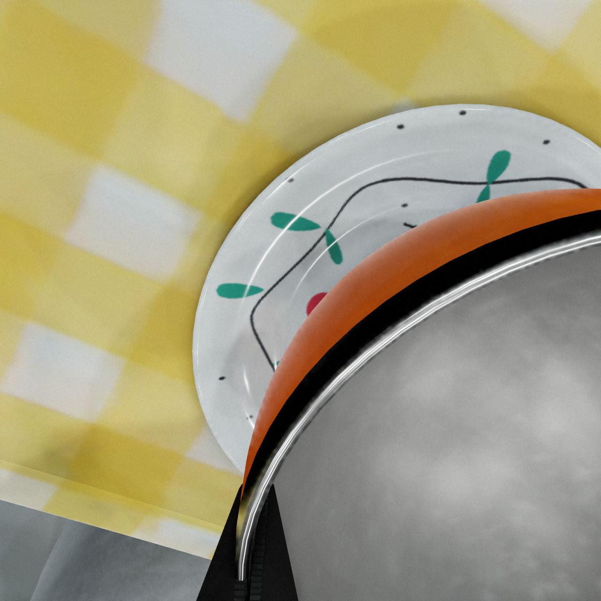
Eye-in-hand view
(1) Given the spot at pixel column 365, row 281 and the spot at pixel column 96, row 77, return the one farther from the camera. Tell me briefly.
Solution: The spot at pixel column 96, row 77 is further away.
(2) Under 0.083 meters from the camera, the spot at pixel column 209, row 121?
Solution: No
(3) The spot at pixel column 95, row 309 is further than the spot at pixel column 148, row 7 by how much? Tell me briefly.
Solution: Just about 0.031 meters.
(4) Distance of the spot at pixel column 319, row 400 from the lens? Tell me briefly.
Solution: The spot at pixel column 319, row 400 sits about 0.079 meters away.
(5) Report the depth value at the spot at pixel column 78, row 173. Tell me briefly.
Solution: I'd say 0.152 meters.
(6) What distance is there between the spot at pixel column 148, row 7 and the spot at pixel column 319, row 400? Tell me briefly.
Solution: My estimate is 0.108 meters.
